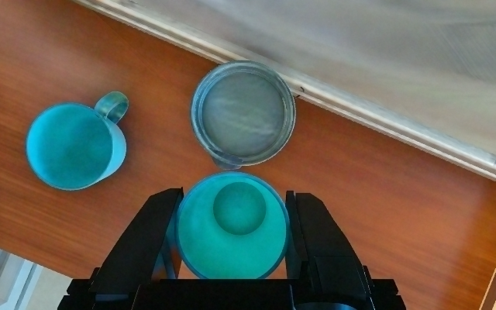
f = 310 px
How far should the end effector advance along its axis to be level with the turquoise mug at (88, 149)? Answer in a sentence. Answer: That'd be 0.110 meters.
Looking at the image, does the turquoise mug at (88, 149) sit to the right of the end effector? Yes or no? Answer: no
